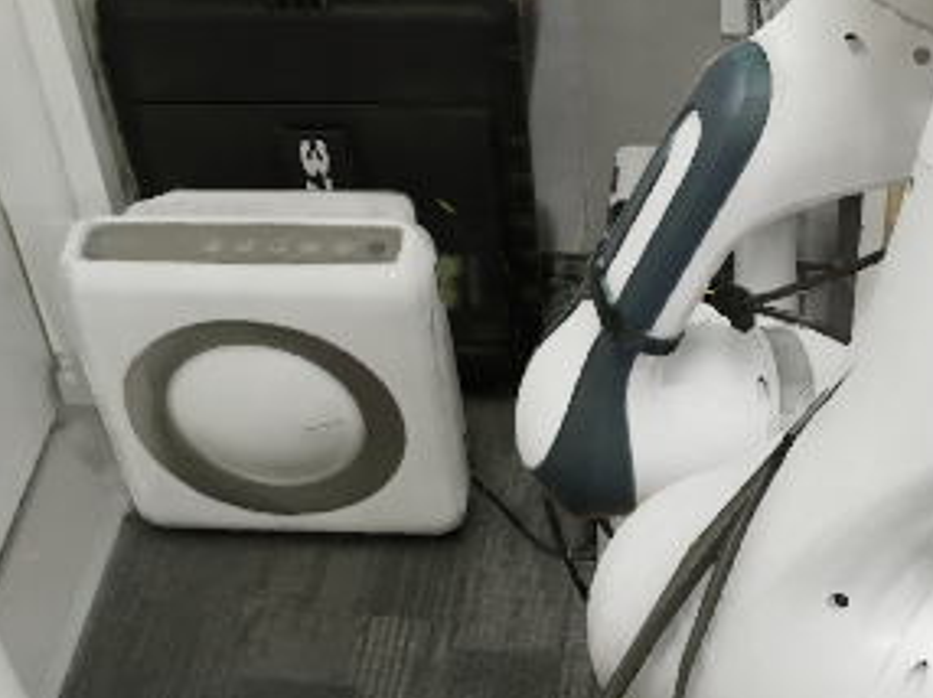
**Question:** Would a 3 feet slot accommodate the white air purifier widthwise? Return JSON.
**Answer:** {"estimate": true}

